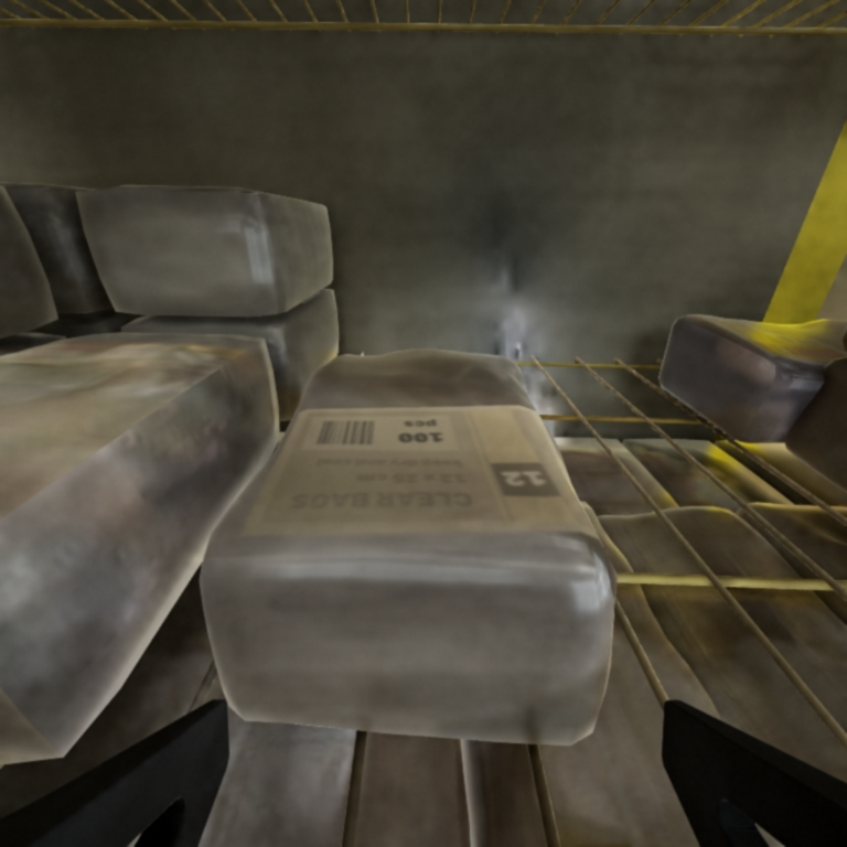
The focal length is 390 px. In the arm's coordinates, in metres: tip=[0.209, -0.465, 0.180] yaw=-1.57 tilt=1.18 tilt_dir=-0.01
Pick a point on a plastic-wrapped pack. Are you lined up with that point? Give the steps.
Plastic-wrapped pack: pixel (401, 465)
Going straight down, the gripper lands: below the image
Error right in the image ≈ -0.011 m
Error up in the image ≈ 0.056 m
Image right, in the arm's axes = (cos(yaw), sin(yaw)) = (cos(-1.57), sin(-1.57)) = (0.001, -1.000)
Image up, in the arm's axes = (-sin(yaw), cos(yaw)) = (1.000, 0.001)
Move = error right × image right + error up × image up = -0.011 × (0.001, -1.000) + 0.056 × (1.000, 0.001) = (0.056, 0.011) m
Target = tip + move = (0.209, -0.465) + (0.056, 0.011) = (0.265, -0.454) m
Length of the move = √(0.056² + 0.011²) = 0.057 m
Lined up (within 0.02 m)? 0.057 ≥ 0.02, so no
